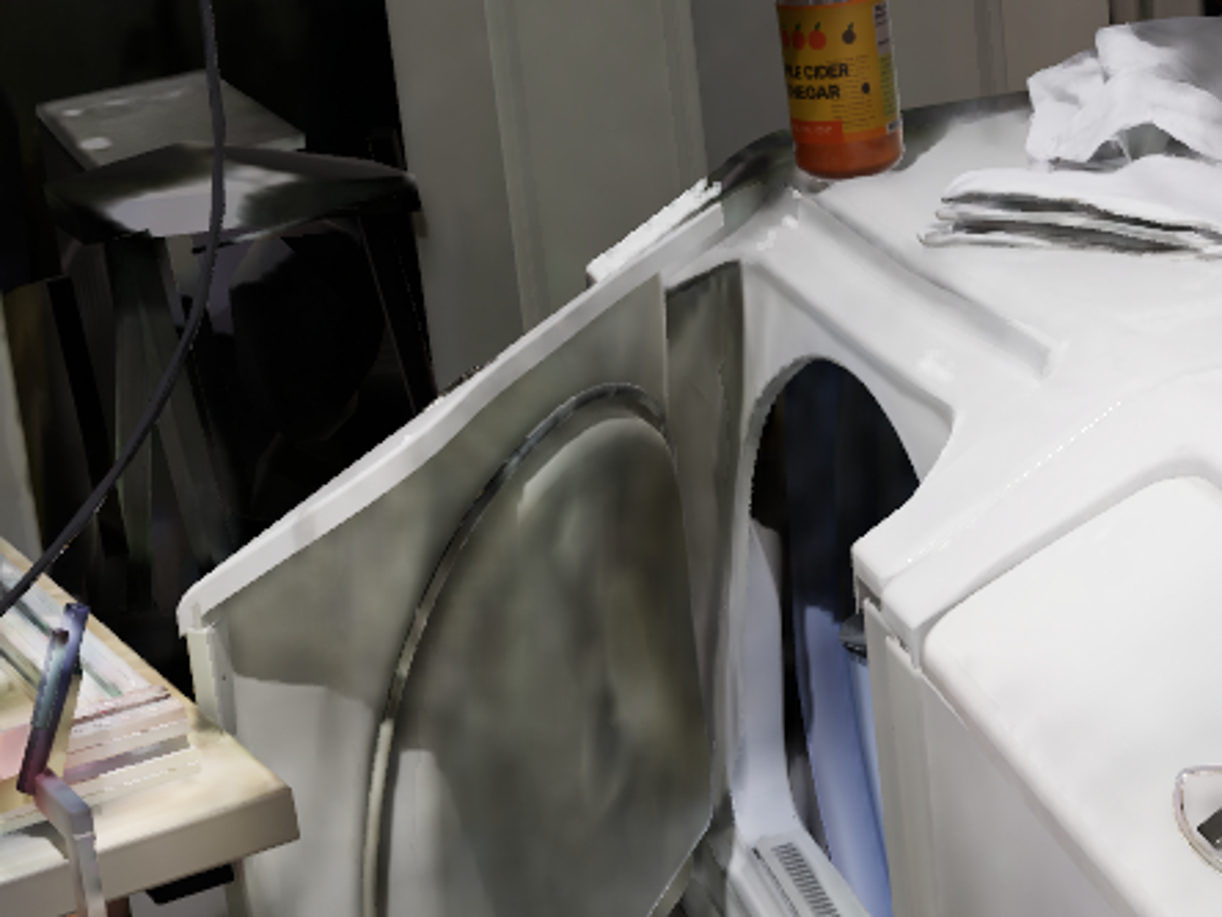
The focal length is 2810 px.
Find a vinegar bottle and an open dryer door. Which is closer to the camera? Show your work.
Vinegar bottle: at (829, 23), depth ≈ 174.4 cm
Open dryer door: at (416, 623), depth ≈ 146.3 cm
Depths: 146.3 < 174.4
Closer to the camera: open dryer door
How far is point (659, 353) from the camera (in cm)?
177.6
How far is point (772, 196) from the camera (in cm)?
187.5
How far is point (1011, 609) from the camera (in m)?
1.202
